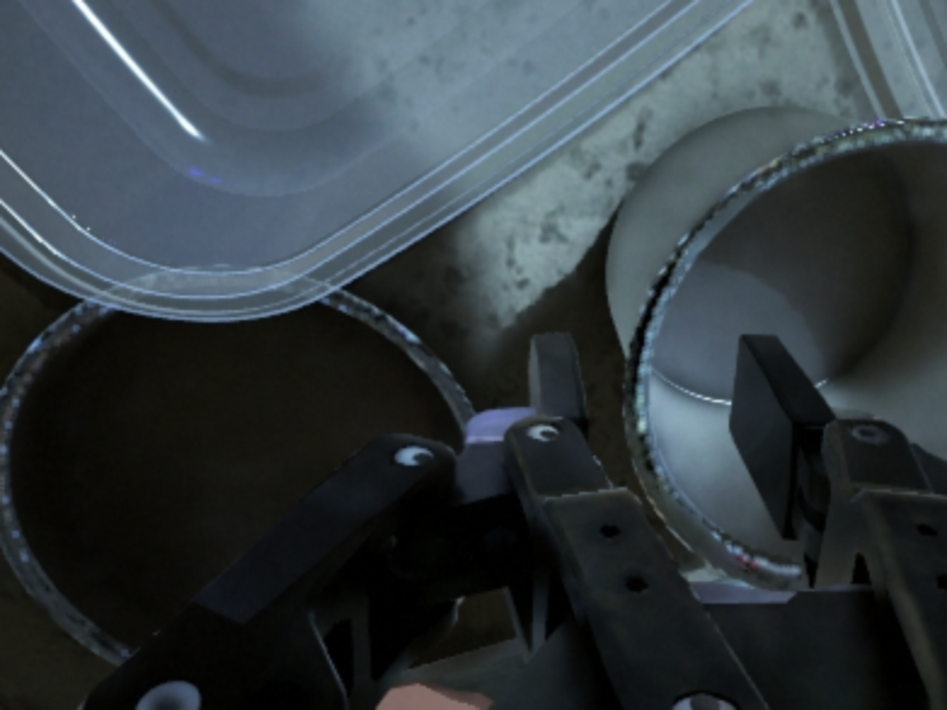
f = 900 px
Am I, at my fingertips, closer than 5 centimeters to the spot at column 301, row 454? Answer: No
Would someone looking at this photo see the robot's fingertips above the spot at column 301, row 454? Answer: Yes
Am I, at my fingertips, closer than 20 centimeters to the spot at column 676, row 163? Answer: Yes
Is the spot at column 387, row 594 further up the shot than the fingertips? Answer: No
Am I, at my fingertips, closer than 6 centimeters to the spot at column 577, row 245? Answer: No
